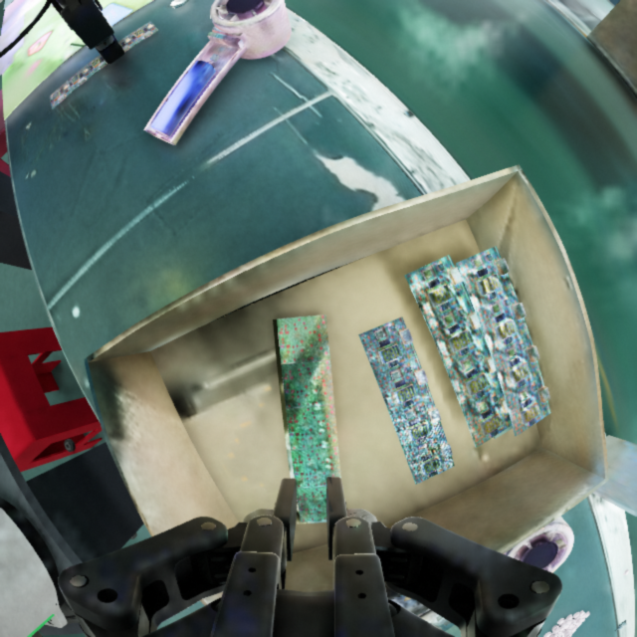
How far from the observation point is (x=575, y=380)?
5.58 inches

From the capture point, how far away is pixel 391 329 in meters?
0.20

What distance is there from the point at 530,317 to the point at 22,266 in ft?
3.03

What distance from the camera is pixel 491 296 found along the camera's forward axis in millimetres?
170

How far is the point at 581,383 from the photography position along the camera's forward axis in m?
0.14

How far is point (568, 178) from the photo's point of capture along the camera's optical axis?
0.22 meters

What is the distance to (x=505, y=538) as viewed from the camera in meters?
0.13

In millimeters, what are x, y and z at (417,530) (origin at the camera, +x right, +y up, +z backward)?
(32, -67, -86)

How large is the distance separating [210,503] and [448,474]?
16.6 centimetres

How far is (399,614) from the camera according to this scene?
0.05 m

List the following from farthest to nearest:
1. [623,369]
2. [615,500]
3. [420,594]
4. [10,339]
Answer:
[10,339]
[623,369]
[615,500]
[420,594]

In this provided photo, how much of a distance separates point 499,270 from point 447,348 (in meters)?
0.06

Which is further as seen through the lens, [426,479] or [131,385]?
[426,479]

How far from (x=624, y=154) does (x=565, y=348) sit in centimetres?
30.8

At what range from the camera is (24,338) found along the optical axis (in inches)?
22.79

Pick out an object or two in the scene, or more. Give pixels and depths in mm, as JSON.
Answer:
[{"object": "pink fan housing", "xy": [240, 34], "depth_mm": 178}, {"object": "circuit board strip", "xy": [298, 395], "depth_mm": 200}]

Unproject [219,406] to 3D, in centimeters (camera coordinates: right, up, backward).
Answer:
(-6.5, -5.8, -20.4)

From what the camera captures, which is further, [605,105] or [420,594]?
[605,105]
